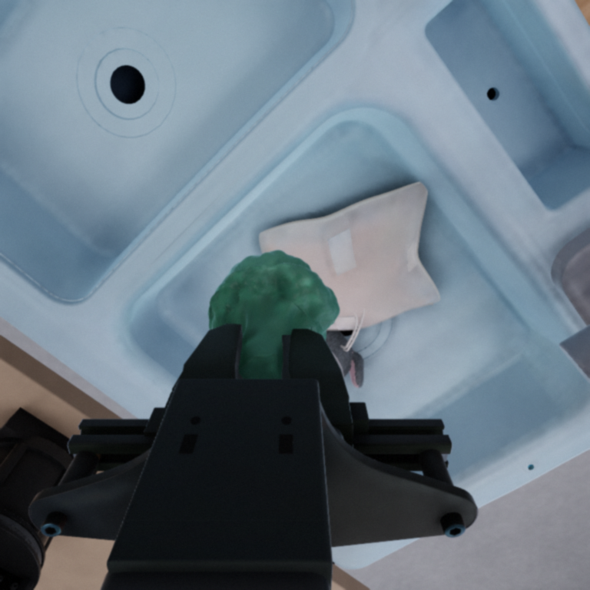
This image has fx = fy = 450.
The distance between the lens and pixel (54, 227) is 243 mm.
Of pixel (211, 130) and pixel (400, 401), the camera is closer to pixel (211, 130).
In camera coordinates, pixel (276, 391) has a depth of 82 mm.
Between pixel (462, 76) and pixel (400, 401), the distance is 199 mm.
